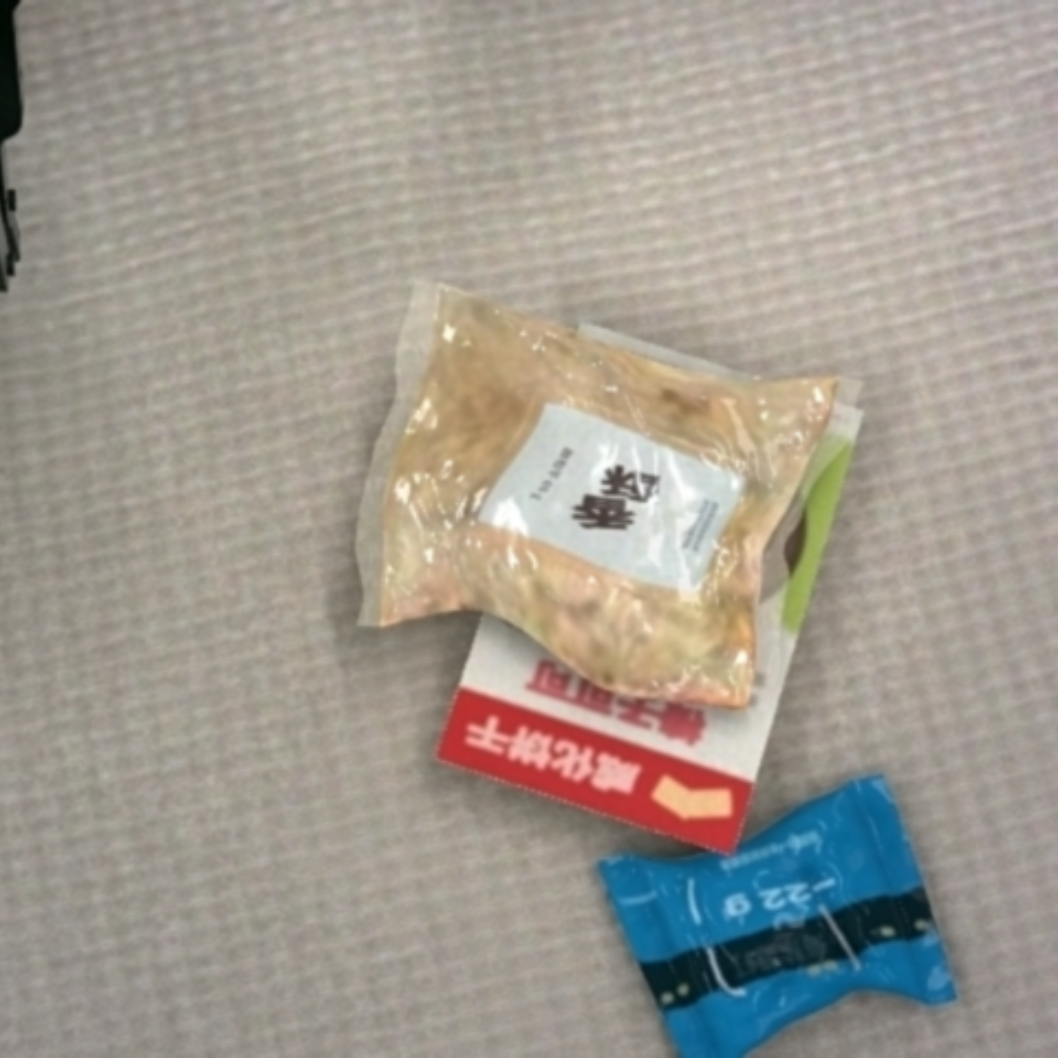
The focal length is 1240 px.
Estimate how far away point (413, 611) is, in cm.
37.7
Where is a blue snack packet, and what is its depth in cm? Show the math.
Location: (801, 951)
Endpoints: (643, 972), (923, 884)
Apparent size = sqrt((923 - 643)^2 + (972 - 884)^2) = 294 px
True size: about 9.9 cm
Distance = focal length * true size / apparent size = 1240 * 9.9 / 294 = 41.8 cm
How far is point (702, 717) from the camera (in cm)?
39.2
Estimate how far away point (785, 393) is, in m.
0.375
